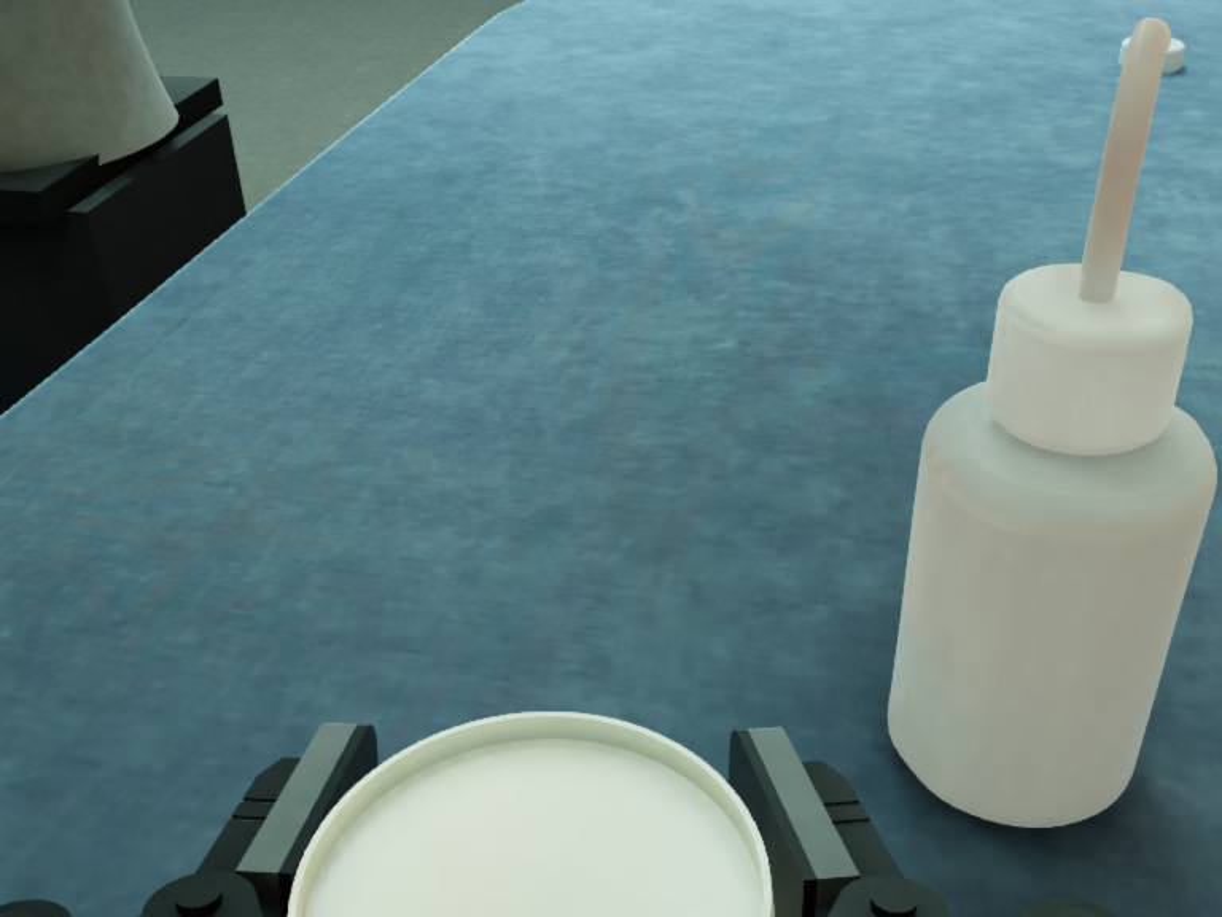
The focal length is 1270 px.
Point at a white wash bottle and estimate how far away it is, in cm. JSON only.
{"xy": [1006, 620], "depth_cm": 23.2}
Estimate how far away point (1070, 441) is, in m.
0.22
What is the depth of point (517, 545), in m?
0.35
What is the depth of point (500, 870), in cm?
14.7
